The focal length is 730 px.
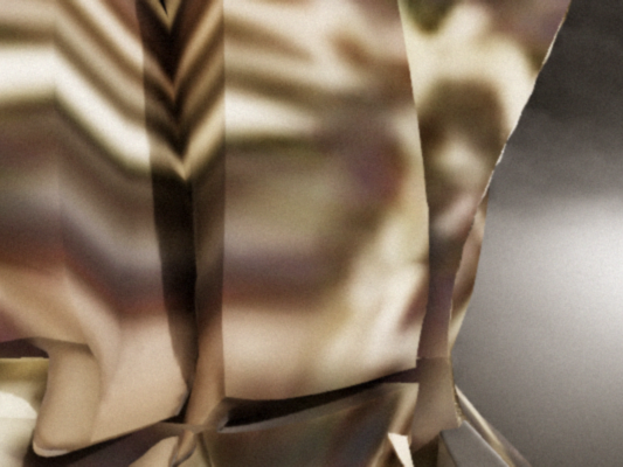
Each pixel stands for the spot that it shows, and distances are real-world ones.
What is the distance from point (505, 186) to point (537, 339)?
58mm

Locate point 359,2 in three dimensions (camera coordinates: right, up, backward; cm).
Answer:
(0.6, 2.8, -9.0)

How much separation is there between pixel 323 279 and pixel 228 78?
0.026m

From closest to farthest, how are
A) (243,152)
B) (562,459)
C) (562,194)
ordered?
1. (243,152)
2. (562,459)
3. (562,194)

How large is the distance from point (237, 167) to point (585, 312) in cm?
20.9

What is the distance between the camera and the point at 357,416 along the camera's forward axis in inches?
3.59

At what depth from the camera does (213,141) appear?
89 mm

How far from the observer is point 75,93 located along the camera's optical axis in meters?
0.087

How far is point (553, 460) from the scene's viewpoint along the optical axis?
0.248 meters

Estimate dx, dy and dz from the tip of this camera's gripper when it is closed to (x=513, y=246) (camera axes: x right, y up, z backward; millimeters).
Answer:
(73, 27, -153)

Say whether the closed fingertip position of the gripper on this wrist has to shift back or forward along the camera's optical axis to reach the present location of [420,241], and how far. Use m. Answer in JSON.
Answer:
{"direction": "back", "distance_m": 0.022}

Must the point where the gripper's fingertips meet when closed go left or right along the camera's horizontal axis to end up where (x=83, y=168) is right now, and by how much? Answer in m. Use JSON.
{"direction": "left", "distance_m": 0.028}

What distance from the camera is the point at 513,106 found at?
0.288 feet

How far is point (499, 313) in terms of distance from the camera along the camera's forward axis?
261mm

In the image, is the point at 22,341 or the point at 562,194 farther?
the point at 562,194

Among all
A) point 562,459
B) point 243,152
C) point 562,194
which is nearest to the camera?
point 243,152

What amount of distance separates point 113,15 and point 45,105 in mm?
23

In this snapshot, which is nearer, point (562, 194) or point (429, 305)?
point (429, 305)

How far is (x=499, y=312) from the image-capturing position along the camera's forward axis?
26.1cm

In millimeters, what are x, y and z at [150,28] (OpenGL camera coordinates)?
(-25, 31, -112)

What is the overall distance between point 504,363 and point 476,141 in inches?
7.23

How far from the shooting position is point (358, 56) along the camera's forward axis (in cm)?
8.9

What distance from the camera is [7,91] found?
0.084 metres

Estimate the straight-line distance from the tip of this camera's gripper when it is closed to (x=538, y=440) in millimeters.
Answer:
161

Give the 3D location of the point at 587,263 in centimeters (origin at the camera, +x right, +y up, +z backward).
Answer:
(10.1, -1.1, -26.4)

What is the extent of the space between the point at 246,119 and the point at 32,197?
0.082 feet
